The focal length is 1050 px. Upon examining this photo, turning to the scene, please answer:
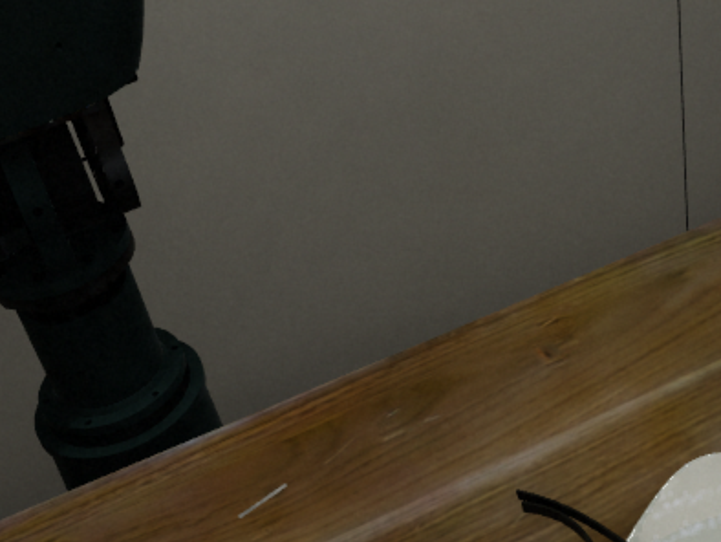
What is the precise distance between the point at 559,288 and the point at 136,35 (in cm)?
36.3

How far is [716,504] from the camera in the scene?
47.6cm

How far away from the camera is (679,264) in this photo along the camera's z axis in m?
0.642

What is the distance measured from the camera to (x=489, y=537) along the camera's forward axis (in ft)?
1.682

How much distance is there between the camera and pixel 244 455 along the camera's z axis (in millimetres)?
591

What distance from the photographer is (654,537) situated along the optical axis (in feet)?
1.543

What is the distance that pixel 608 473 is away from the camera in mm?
527

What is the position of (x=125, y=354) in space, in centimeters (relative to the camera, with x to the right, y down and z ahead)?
(-20.4, 7.1, 93.6)

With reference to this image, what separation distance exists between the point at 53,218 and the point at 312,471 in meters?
0.369

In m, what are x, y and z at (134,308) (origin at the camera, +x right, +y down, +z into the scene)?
(-0.197, 0.032, 0.936)

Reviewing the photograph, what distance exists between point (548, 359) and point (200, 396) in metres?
0.472

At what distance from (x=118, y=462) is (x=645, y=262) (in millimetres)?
522

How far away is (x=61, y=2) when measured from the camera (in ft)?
2.334

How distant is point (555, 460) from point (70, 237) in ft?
1.710

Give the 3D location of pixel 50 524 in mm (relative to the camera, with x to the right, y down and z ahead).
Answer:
(-163, 133, 581)

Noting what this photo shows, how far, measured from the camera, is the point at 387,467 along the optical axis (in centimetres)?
56.1

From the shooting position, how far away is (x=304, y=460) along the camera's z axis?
22.76 inches
